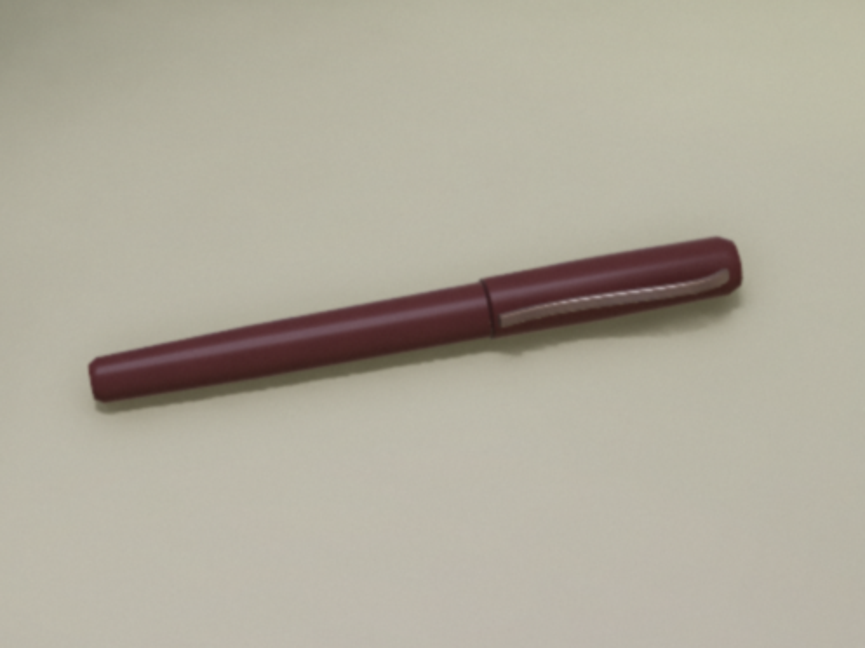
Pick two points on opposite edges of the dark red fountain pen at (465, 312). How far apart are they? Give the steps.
Real span ≈ 13.9 cm
Opposite edges: (90, 381), (741, 262)
Apparent span = √((741 − 90)² + (381 − 262)²) = 662 px
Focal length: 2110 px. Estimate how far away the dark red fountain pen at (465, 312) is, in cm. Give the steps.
Distance from the camera = focal length × real span / apparent span = 2110 × 13.9 / 662 = 44.3 cm
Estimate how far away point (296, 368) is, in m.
0.443
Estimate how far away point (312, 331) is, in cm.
44.1
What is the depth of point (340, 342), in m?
0.441
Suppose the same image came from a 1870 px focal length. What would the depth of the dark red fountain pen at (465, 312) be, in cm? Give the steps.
Distance from the camera = focal length × real span / apparent span = 1870 × 13.9 / 662 = 39.3 cm
